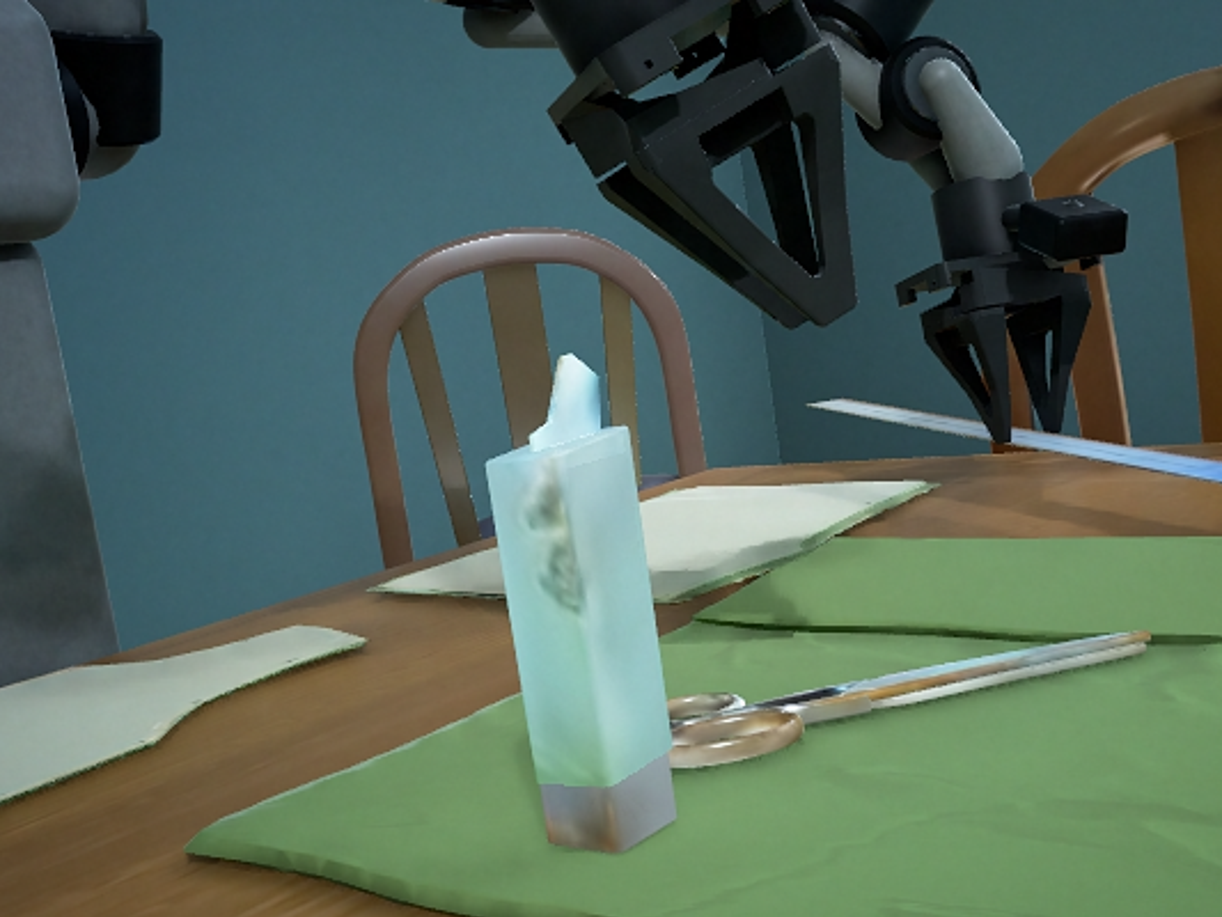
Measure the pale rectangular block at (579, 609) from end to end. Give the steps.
Real size ≈ 10.3 cm
Edge pixels: (550, 399), (605, 786)
Size in the image = sqrt((605 - 550)^2 + (786 - 399)^2) = 391 px
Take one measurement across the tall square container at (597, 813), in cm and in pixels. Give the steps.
Real size ≈ 3.6 cm
Edge pixels: (545, 827), (673, 794)
Size in the image = sqrt((673 - 545)^2 + (827 - 794)^2) = 132 px
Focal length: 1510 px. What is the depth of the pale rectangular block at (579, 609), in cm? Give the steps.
Distance = focal length * real size / size in the image = 1510 * 10.3 / 391 = 39.8 cm
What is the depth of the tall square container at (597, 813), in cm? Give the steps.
Distance = focal length * real size / size in the image = 1510 * 3.6 / 132 = 41.2 cm
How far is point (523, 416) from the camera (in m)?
1.863
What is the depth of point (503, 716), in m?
0.552
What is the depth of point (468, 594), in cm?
82.4
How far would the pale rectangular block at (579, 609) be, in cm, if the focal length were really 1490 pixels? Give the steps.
Distance = focal length * real size / size in the image = 1490 * 10.3 / 391 = 39.3 cm
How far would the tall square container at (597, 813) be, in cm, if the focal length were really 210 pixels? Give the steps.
Distance = focal length * real size / size in the image = 210 * 3.6 / 132 = 5.7 cm
